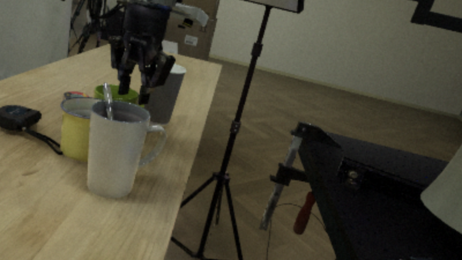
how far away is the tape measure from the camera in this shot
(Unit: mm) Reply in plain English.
618 millimeters.
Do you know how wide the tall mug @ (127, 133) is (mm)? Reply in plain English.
Just about 112 millimeters.
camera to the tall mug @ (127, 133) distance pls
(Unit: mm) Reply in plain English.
Depth: 474 millimeters.
